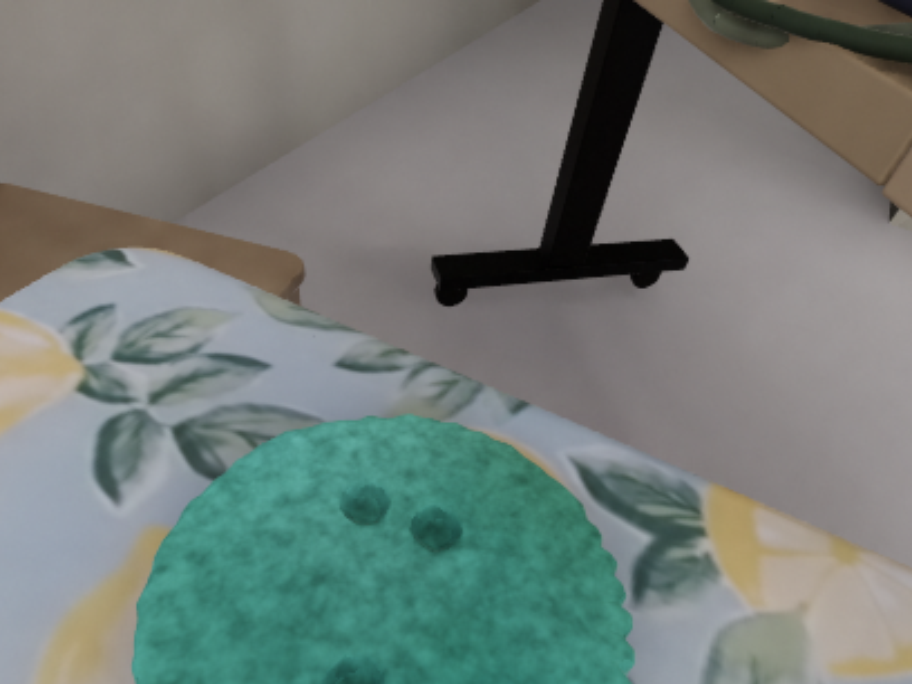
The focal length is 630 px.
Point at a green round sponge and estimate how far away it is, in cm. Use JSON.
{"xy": [495, 604], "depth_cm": 12.6}
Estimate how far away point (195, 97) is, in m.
1.408
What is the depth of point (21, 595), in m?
0.149
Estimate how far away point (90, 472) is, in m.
0.173
